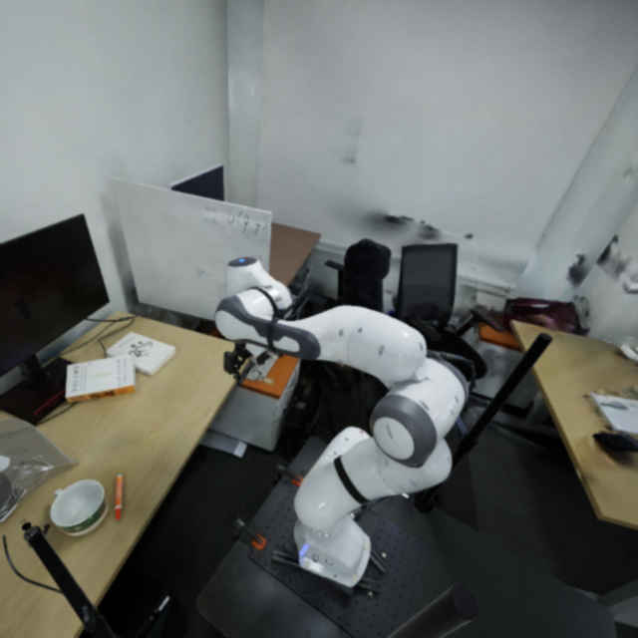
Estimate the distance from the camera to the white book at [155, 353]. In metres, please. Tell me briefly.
Depth: 1.42m.

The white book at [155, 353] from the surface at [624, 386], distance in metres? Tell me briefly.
Somewhere around 2.30m.

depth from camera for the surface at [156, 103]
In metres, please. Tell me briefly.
Somewhere near 1.64m.

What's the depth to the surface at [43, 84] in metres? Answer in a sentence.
The camera is 1.13m from the surface at [43, 84].

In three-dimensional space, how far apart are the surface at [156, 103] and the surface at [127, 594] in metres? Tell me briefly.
Around 2.08m, point to point.

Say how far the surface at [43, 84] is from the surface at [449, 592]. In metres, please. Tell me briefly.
Approximately 1.71m.

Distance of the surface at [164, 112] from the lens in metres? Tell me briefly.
Somewhere near 1.72m.

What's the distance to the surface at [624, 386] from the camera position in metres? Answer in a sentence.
I'd say 1.68m.

